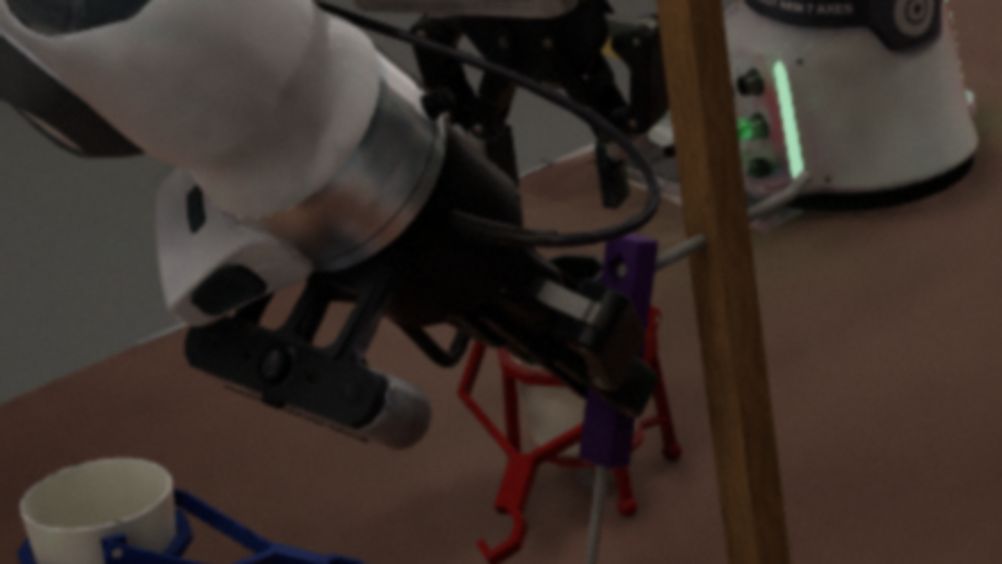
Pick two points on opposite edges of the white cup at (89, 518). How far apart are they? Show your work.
Physical size ≈ 7.3 cm
Edges: (29, 537), (173, 493)
Size in the image = √((173 − 29)² + (537 − 493)²) = 151 px
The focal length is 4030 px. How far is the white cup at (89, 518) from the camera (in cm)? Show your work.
Depth = focal length × physical size / size in the image = 4030 × 7.3 / 151 = 194.8 cm
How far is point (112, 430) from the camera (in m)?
2.333
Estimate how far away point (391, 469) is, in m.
2.245
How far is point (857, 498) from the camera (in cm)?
214.8
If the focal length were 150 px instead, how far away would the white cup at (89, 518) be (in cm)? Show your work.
Depth = focal length × physical size / size in the image = 150 × 7.3 / 151 = 7.3 cm
